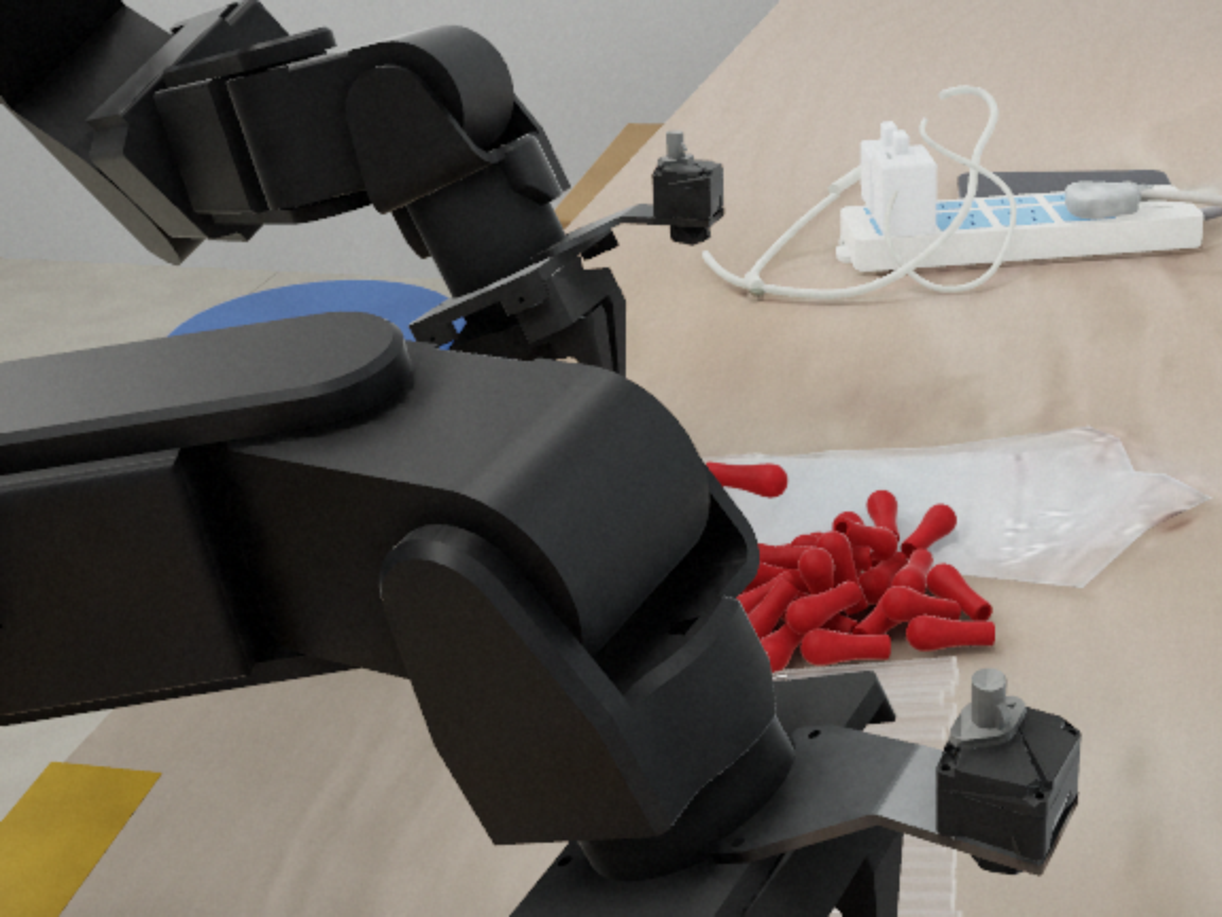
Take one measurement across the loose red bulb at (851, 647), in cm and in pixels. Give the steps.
Real size ≈ 3.8 cm
Edge pixels: (800, 647), (890, 647)
Apparent size = 890 - 800 = 90 px
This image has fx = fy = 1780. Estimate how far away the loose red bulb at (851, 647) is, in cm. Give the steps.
Distance = focal length × real size / apparent size = 1780 × 3.8 / 90 = 75.2 cm
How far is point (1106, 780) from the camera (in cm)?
68.0
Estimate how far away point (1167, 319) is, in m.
1.09
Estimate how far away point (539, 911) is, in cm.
42.4
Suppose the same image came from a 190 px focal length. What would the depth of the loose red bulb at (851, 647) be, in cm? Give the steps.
Distance = focal length × real size / apparent size = 190 × 3.8 / 90 = 8.0 cm
